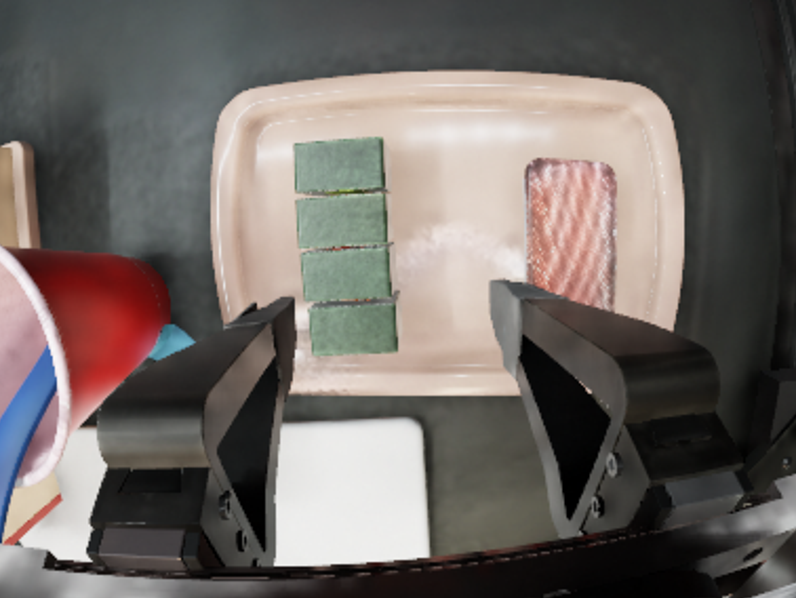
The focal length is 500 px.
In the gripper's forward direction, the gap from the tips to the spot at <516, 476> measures 0.03 m.
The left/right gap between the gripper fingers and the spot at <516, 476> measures 0.07 m right.
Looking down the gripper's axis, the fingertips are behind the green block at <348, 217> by 0.06 m.
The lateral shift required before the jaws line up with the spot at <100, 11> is 0.15 m left.
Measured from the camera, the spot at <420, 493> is 0.26 m away.
